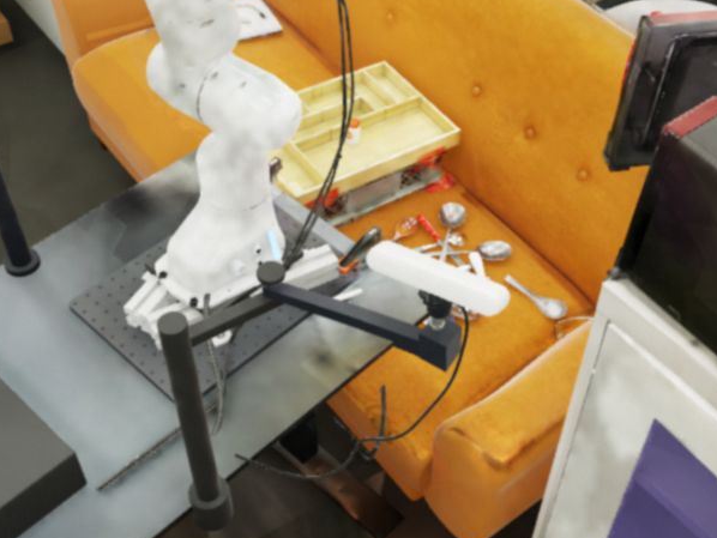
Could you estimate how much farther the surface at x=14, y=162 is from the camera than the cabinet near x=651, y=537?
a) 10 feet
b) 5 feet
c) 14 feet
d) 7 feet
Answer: b)
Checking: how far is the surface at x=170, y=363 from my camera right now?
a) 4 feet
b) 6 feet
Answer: a)
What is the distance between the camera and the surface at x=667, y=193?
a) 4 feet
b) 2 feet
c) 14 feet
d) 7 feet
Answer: a)
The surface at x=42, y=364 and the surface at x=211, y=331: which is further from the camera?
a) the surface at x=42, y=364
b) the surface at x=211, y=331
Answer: a)
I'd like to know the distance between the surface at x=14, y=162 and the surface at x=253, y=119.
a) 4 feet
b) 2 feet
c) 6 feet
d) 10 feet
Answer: c)
